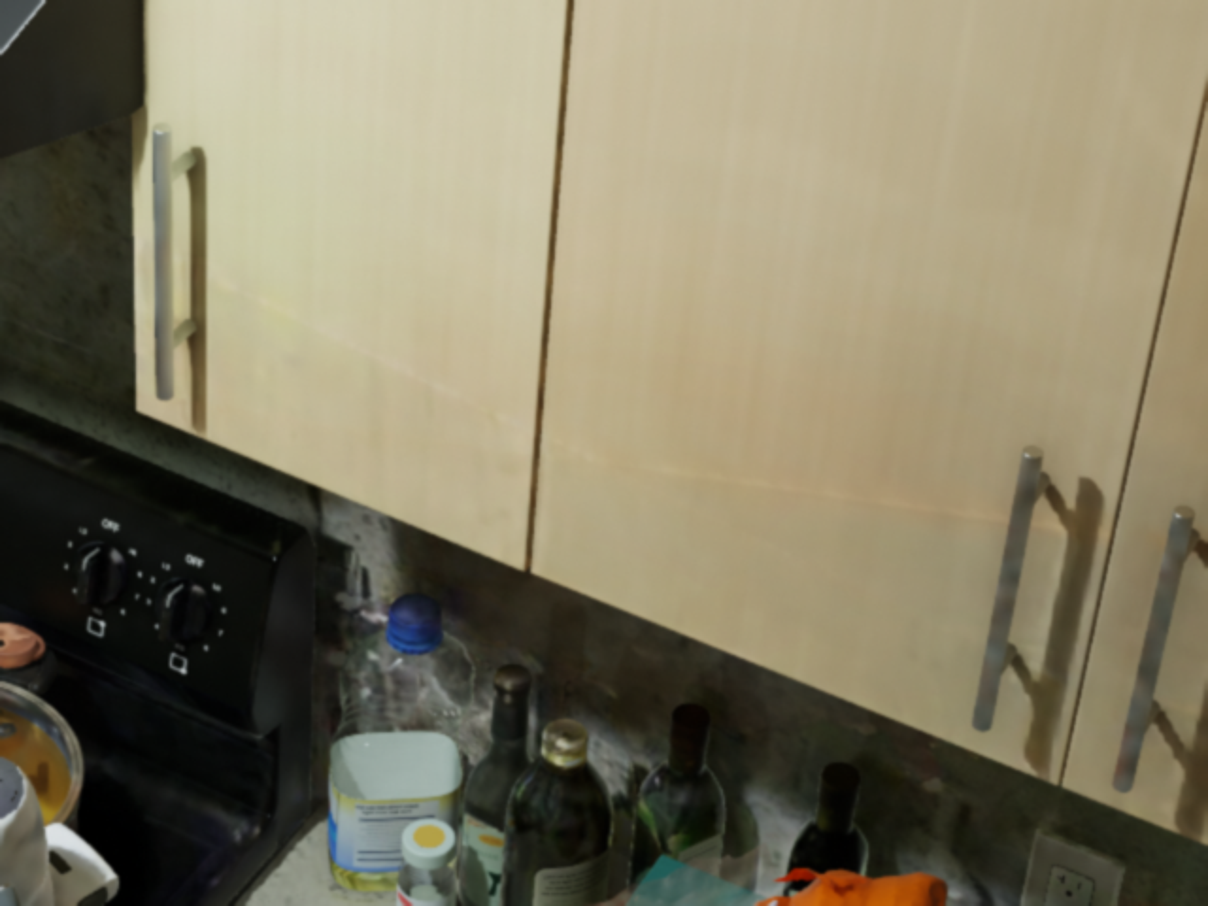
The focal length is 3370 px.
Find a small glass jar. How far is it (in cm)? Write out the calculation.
Pixel: (416, 872)
Edges: (402, 862), (454, 862)
Apparent span = 454 - 402 = 52 px
Real span ~ 4.1 cm
Depth = focal length * real span / apparent span = 3370 * 4.1 / 52 = 265.7 cm
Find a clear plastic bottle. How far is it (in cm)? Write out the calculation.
Pixel: (401, 742)
Edges: (332, 736), (460, 750)
Apparent span = sqrt((460 - 332)**2 + (750 - 736)**2) = 129 px
Real span ~ 10.4 cm
Depth = focal length * real span / apparent span = 3370 * 10.4 / 129 = 271.7 cm
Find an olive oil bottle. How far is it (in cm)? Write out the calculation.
Pixel: (574, 840)
Edges: (504, 829), (611, 837)
Apparent span = sqrt((611 - 504)**2 + (837 - 829)**2) = 107 px
Real span ~ 8.2 cm
Depth = focal length * real span / apparent span = 3370 * 8.2 / 107 = 258.3 cm
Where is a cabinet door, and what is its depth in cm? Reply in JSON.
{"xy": [278, 295], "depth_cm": 212.3}
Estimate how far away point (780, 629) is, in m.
2.065
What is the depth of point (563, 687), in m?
2.628
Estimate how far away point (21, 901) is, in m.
2.149
